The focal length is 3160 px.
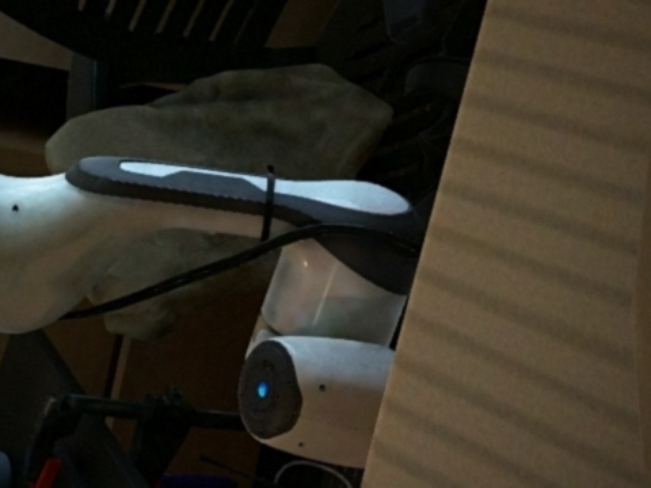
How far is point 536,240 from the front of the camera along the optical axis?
4.088 ft

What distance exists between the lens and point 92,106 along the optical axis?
2.752 metres

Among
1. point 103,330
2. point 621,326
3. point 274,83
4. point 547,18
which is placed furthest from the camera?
point 103,330

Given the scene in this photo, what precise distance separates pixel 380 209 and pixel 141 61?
58.2cm

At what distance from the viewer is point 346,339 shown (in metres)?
2.245

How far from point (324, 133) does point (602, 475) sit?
1578 millimetres

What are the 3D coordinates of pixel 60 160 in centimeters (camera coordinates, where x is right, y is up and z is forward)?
(-22.8, 7.2, 271.8)

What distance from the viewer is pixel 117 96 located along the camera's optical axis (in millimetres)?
2779

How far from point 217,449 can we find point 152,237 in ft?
3.060

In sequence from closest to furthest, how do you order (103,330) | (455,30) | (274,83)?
(455,30)
(274,83)
(103,330)

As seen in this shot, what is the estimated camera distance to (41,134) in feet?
12.139

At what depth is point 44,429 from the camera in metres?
2.592

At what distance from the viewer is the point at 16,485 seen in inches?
106.76

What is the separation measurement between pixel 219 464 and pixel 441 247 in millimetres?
1372

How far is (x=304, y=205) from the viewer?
223.0 centimetres

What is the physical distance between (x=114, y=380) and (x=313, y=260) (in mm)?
1309

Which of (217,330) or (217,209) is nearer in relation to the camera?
(217,209)

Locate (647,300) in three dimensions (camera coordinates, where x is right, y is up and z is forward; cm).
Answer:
(10.9, -1.9, 107.1)

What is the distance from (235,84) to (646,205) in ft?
5.539

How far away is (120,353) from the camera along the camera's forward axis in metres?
3.508

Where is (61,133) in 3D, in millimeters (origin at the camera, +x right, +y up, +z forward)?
(-228, 96, 2732)

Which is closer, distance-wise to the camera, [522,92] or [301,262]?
[522,92]

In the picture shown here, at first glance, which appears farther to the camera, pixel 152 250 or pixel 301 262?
pixel 152 250
